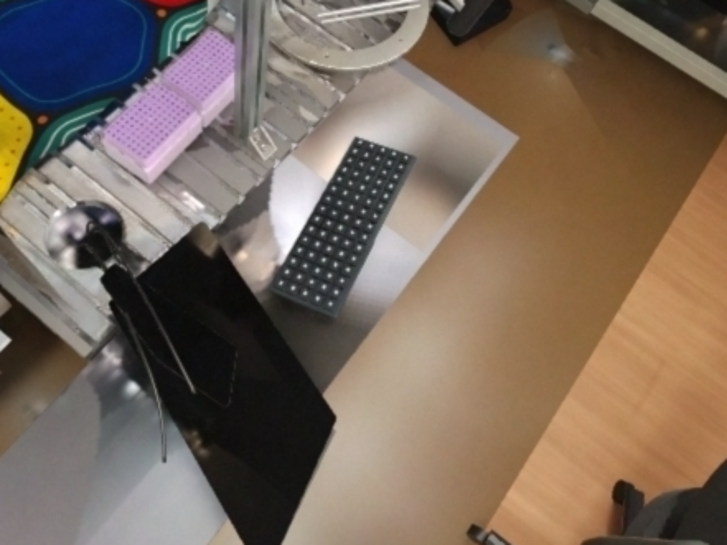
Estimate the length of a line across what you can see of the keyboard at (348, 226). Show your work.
Real size ≈ 10.3 cm
Opposite edges: (313, 208), (375, 240)
Size in the image = √((375 − 313)² + (240 − 208)²) = 70 px
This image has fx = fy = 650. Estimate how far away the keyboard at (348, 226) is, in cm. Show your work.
Distance = focal length × real size / size in the image = 650 × 10.3 / 70 = 95.6 cm
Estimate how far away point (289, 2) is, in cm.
107.7
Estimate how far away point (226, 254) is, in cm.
87.5
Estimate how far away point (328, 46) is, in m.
1.050
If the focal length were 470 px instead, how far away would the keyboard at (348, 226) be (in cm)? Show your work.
Distance = focal length × real size / size in the image = 470 × 10.3 / 70 = 69.2 cm
